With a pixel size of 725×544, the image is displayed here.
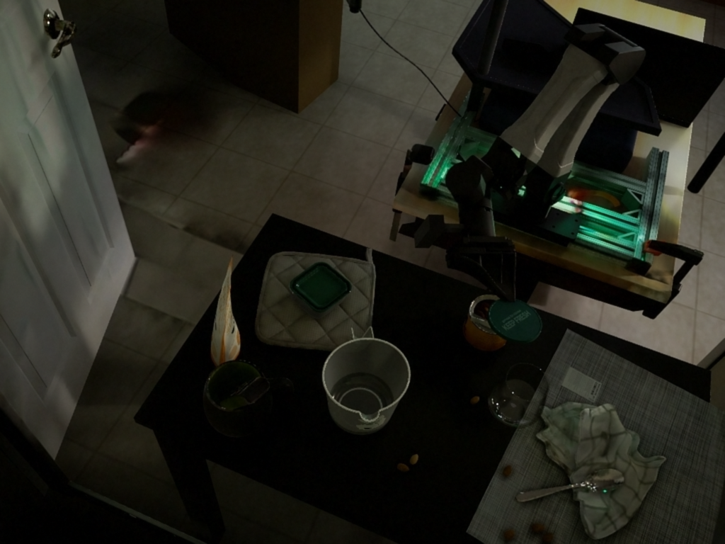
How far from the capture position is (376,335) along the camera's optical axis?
1154 mm

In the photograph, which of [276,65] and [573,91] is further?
[276,65]

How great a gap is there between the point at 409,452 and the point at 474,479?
0.364ft

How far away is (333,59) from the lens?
106.99 inches

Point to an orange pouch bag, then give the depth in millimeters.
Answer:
(224, 338), 986 millimeters

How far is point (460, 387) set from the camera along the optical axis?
110.4 cm

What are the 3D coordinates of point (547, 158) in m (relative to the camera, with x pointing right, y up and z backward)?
(0.344, 0.211, -1.170)

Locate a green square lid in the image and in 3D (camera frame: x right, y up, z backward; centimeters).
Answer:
(314, 283), at (-8.7, -2.1, -114.6)

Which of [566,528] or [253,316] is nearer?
[566,528]

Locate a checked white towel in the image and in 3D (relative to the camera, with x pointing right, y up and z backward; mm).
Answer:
(586, 443), at (359, -275, -1010)

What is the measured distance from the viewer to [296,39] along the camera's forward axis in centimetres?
240.4

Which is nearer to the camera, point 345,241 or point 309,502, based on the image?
point 309,502

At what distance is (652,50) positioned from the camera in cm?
147.9

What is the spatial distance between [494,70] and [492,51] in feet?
0.236

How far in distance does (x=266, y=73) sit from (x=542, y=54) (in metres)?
1.424

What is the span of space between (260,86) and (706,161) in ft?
6.019

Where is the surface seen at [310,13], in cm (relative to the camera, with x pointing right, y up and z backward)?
(-19.7, 97.8, -238.2)

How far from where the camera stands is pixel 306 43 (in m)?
2.459

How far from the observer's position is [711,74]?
1.469 metres

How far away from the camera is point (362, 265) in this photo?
122.7 cm

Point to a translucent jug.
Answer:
[372,380]

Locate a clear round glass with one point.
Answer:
(520, 389)

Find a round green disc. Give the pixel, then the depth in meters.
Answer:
(512, 326), 0.990 meters
